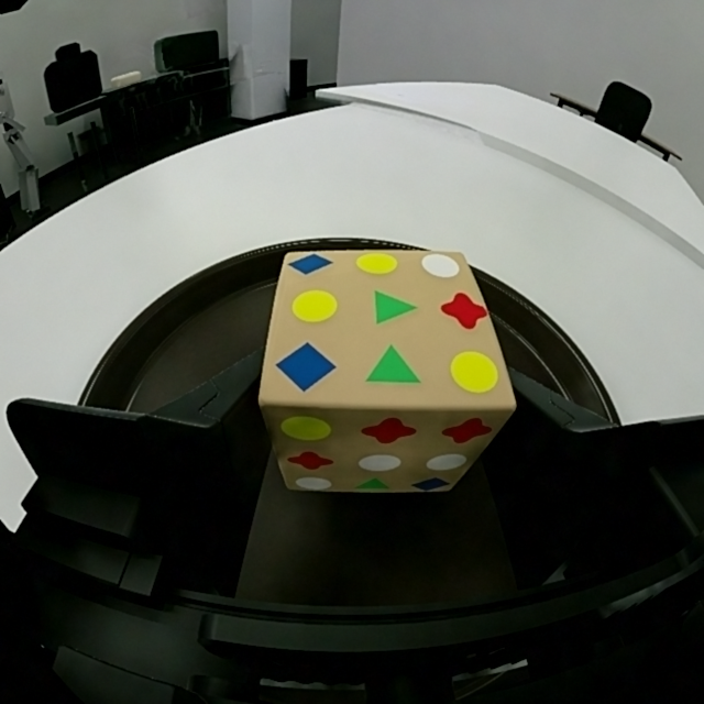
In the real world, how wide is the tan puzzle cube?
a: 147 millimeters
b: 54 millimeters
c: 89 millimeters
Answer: b
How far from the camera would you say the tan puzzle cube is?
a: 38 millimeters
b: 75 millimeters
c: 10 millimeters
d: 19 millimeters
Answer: b
